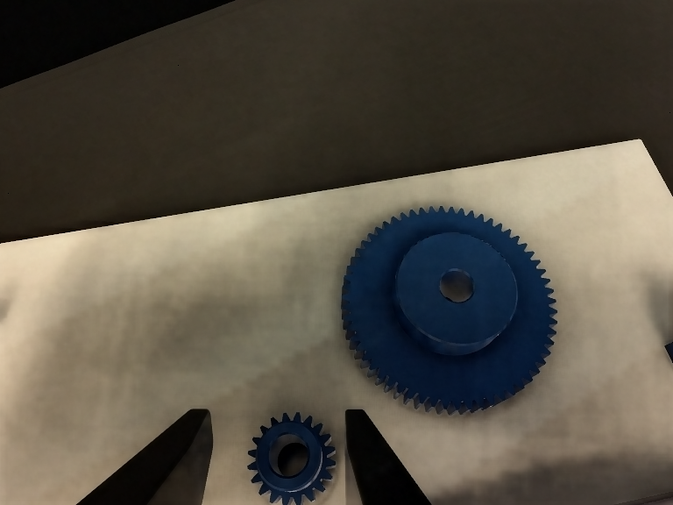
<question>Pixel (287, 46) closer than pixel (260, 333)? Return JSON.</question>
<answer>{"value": false}</answer>
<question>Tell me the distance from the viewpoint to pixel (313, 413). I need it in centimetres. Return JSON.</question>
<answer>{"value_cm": 14.4}</answer>
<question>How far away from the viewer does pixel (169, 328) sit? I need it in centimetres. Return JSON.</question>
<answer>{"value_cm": 15.4}</answer>
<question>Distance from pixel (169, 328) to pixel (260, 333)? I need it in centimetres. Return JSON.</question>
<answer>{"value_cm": 2.8}</answer>
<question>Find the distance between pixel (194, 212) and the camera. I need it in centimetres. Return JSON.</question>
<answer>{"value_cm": 17.1}</answer>
